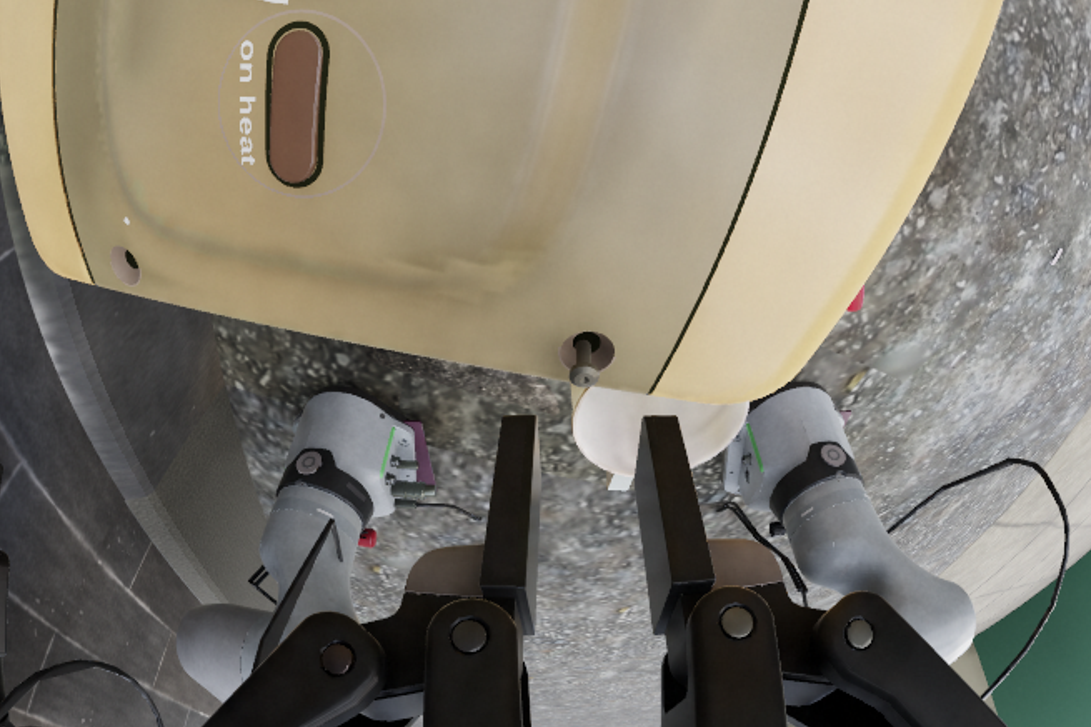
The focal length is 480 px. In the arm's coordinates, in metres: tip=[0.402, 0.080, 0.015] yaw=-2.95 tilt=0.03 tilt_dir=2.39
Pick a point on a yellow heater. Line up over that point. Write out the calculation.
Yellow heater: at (866, 114)
Going straight down, the gripper lands at: (585, 387)
Error right in the picture ≈ 0.060 m
Error up in the picture ≈ 0.068 m
Picture right, in the arm's axes = (cos(yaw), sin(yaw)) = (cos(-2.95), sin(-2.95)) = (-0.982, -0.190)
Picture up, in the arm's axes = (-sin(yaw), cos(yaw)) = (0.190, -0.982)
Move = error right × picture right + error up × picture up = 0.060 × (-0.982, -0.190) + 0.068 × (0.190, -0.982) = (-0.046, -0.078) m
New position = tip + move = (0.402, 0.080) + (-0.046, -0.078) = (0.356, 0.002) m
Length of the move = √((-0.046)² + (-0.078)²) = 0.091 m
Lined up to begin with (within 0.02 m)? 0.091 ≥ 0.02, so no
